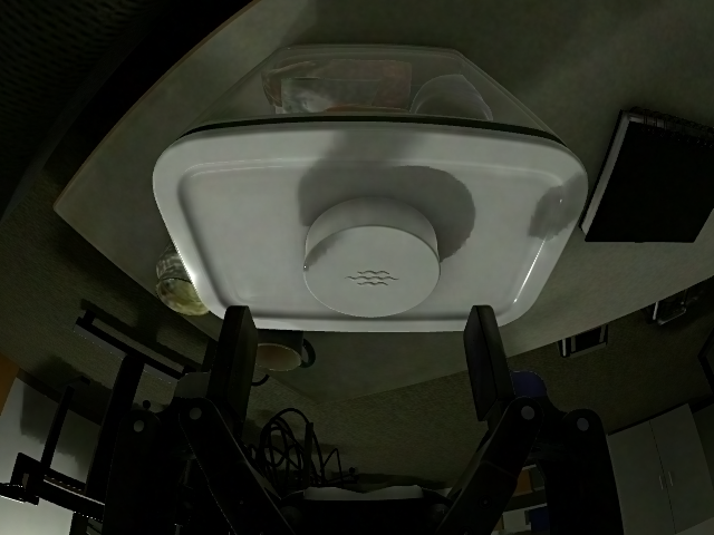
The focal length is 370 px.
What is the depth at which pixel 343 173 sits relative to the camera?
116 millimetres

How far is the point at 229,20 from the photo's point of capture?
202 millimetres

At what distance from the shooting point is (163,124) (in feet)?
0.844

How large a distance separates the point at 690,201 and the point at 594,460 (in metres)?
0.364

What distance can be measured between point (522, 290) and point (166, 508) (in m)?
0.164

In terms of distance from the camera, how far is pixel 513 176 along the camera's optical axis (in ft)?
0.375

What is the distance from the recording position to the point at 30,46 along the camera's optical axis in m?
0.199

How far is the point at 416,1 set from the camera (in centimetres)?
19.4

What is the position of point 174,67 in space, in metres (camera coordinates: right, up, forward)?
(-0.137, 0.151, 0.223)

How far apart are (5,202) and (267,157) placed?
0.583 metres

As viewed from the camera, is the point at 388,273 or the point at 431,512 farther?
the point at 388,273

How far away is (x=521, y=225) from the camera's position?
0.130 metres

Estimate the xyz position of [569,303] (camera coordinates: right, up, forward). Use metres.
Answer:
(0.281, -0.048, 0.426)

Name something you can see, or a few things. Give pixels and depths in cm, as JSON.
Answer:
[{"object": "clear container", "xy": [456, 88], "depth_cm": 13.7}, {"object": "black book", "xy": [648, 185], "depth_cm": 26.2}]

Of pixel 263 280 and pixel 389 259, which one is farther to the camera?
pixel 263 280

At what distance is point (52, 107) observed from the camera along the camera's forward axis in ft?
0.916

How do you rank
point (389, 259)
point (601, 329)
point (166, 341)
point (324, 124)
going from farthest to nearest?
point (166, 341) → point (601, 329) → point (389, 259) → point (324, 124)

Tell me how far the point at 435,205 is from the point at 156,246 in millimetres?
341
